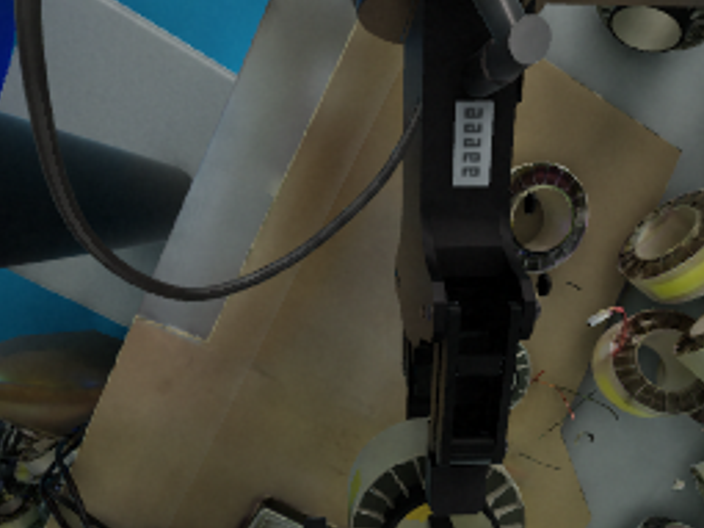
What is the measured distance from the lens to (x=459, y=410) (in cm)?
12.9

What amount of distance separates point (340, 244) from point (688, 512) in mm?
375

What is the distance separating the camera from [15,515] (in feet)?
2.30

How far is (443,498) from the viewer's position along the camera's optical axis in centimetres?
12.9

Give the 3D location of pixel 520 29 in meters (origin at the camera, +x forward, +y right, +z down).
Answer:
(0.095, 0.033, -0.042)

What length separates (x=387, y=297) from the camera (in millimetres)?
317

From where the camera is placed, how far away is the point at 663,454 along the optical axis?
0.34 m

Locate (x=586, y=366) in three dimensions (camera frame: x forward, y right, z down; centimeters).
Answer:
(32.6, 18.0, 8.5)

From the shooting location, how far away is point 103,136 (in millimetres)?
786

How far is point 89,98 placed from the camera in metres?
0.78

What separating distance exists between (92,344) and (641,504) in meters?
1.05

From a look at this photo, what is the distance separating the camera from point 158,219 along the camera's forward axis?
2.027 ft

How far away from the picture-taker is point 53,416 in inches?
27.28

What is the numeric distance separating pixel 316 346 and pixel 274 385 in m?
0.04

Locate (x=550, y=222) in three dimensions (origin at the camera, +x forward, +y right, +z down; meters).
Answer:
(0.304, 0.133, -0.020)
